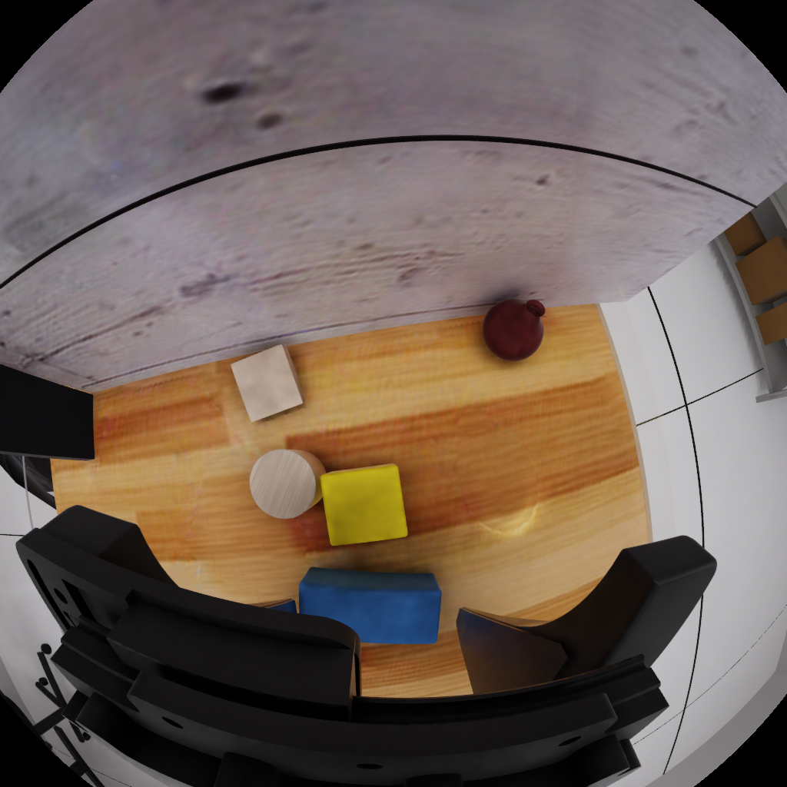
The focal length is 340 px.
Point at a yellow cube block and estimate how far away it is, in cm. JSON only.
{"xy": [351, 499], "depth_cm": 13.5}
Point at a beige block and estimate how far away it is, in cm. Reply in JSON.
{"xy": [267, 396], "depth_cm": 16.1}
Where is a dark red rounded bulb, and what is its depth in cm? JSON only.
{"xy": [503, 332], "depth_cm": 15.3}
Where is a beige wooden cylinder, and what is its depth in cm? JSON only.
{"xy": [285, 475], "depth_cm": 13.8}
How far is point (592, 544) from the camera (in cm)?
16.3
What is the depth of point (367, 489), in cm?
13.6
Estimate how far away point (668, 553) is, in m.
0.041
